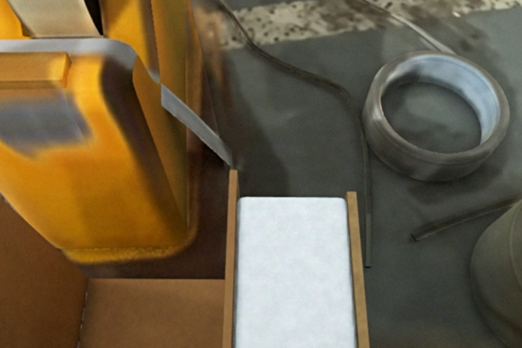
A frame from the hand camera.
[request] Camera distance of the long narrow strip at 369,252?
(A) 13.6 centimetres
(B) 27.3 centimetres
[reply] (B)
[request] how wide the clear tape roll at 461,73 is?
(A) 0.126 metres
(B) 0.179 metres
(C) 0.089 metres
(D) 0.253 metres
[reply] (C)
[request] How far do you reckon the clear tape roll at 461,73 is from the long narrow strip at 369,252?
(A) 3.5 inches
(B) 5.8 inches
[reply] (B)
